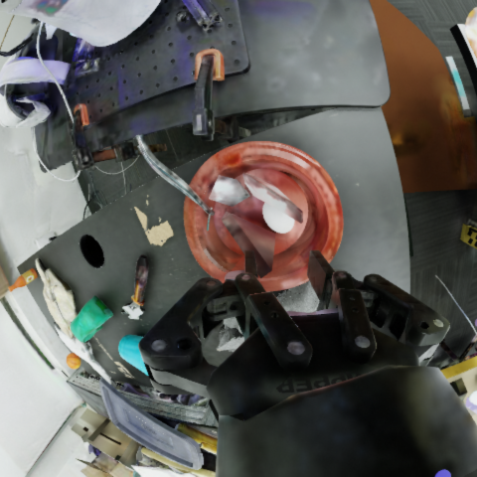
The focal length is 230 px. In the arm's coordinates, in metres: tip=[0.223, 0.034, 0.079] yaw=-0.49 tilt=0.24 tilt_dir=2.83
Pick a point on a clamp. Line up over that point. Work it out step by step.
Clamp: at (231, 130)
Going straight down, the gripper lands at: (285, 228)
Offset right in the picture ≈ -0.080 m
Offset up in the picture ≈ 0.103 m
Picture right, in the arm's axes = (cos(yaw), sin(yaw)) = (cos(-0.49), sin(-0.49)) = (0.882, -0.471)
Picture up, in the arm's axes = (-sin(yaw), cos(yaw)) = (0.471, 0.882)
Move = offset right * picture right + offset up * picture up = -0.080 * (0.882, -0.471) + 0.103 * (0.471, 0.882) = (-0.022, 0.129) m
Goal = tip + move = (0.223, 0.034) + (-0.022, 0.129) = (0.201, 0.163) m
Distance to move = sqrt((-0.022)^2 + 0.129^2) = 0.131 m
Lined up already (within 0.02 m)? 0.131 >= 0.02, so no
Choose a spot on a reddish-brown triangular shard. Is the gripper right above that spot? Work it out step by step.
Reddish-brown triangular shard: at (252, 234)
Going straight down, the gripper lands at: (285, 228)
Offset right in the picture ≈ -0.033 m
Offset up in the picture ≈ -0.005 m
Picture right, in the arm's axes = (cos(yaw), sin(yaw)) = (cos(-0.49), sin(-0.49)) = (0.882, -0.471)
Picture up, in the arm's axes = (-sin(yaw), cos(yaw)) = (0.471, 0.882)
Move = offset right * picture right + offset up * picture up = -0.033 * (0.882, -0.471) + (-0.005) * (0.471, 0.882) = (-0.031, 0.011) m
Goal = tip + move = (0.223, 0.034) + (-0.031, 0.011) = (0.192, 0.045) m
Distance to move = sqrt((-0.031)^2 + 0.011^2) = 0.033 m
Lined up (within 0.02 m)? 0.033 >= 0.02, so no
